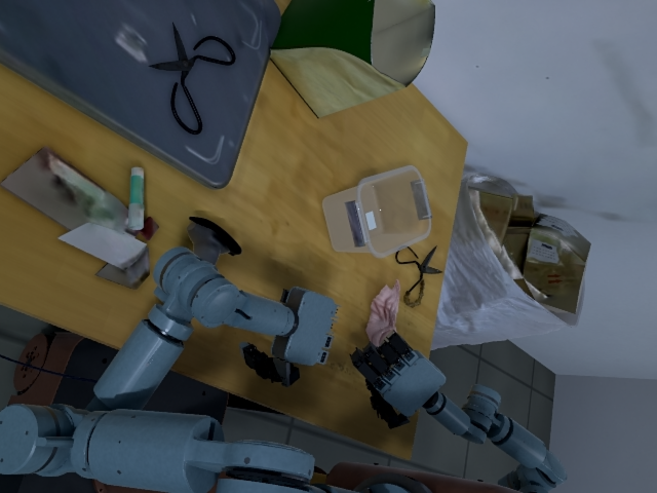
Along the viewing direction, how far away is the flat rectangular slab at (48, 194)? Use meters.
Around 0.91 m.
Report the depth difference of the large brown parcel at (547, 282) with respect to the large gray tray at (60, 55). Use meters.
Around 0.89 m.
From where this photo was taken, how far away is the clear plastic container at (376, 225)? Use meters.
Around 1.47 m.
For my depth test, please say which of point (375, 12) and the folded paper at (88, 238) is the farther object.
Point (375, 12).
